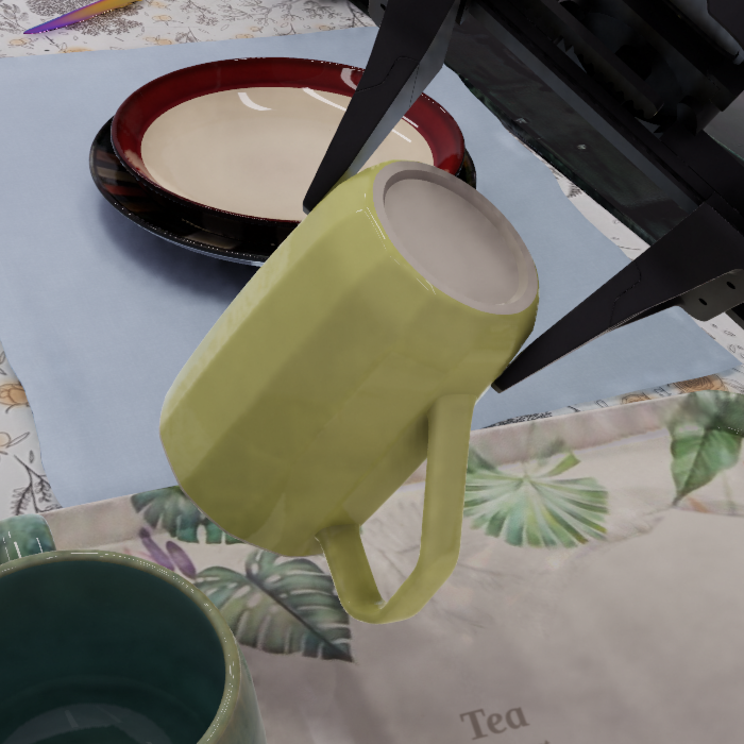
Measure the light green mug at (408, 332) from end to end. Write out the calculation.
Physical size ≈ 12.9 cm
Opposite edges: (263, 550), (493, 205)
Size in pixels = √((493 - 263)² + (550 - 205)²) = 415 px
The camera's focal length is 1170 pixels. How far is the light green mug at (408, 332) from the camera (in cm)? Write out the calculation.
Distance from the camera = focal length × physical size / size in pixels = 1170 × 12.9 / 415 = 36.4 cm
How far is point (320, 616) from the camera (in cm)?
45.5
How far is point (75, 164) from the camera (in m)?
0.72
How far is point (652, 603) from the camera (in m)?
0.47
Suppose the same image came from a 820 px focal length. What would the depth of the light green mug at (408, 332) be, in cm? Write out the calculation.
Distance from the camera = focal length × physical size / size in pixels = 820 × 12.9 / 415 = 25.5 cm
